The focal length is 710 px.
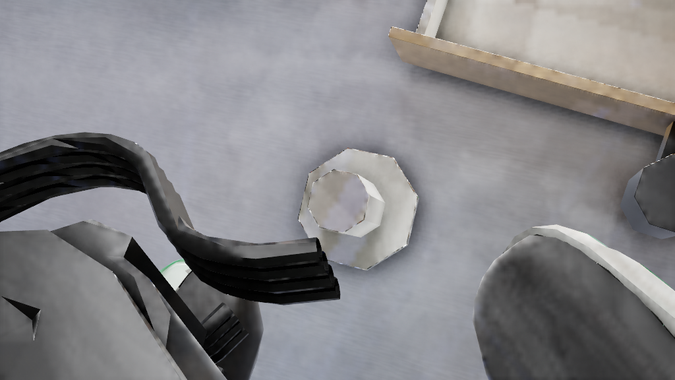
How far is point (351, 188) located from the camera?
0.687 feet

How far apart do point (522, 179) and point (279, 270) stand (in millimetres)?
210

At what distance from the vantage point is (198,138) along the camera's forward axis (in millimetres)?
269

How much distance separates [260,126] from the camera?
263 mm

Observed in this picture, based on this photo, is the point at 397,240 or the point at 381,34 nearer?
the point at 397,240

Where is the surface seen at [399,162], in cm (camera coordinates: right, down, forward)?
(2.2, -1.0, 24.9)

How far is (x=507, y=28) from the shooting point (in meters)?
0.24

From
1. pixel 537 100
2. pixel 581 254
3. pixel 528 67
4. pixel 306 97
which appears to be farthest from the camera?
pixel 306 97

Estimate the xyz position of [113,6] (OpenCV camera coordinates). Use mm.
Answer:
(-90, -73, 285)

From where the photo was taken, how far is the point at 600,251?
98 millimetres

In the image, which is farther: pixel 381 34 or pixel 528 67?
pixel 381 34

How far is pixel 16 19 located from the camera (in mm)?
296

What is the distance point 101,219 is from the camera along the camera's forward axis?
0.903 ft

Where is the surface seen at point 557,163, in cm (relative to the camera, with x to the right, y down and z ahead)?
(7.3, -0.9, 23.5)

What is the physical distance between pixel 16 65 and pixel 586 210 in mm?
230

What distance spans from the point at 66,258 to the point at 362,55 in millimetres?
231

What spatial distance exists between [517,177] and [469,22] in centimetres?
5.5

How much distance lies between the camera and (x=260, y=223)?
0.850 feet

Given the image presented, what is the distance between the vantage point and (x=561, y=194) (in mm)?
234

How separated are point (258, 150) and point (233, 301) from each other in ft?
0.53

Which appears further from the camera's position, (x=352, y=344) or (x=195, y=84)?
(x=195, y=84)

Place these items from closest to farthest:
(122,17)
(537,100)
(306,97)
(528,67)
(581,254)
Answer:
(581,254), (528,67), (537,100), (306,97), (122,17)

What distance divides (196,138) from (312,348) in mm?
90
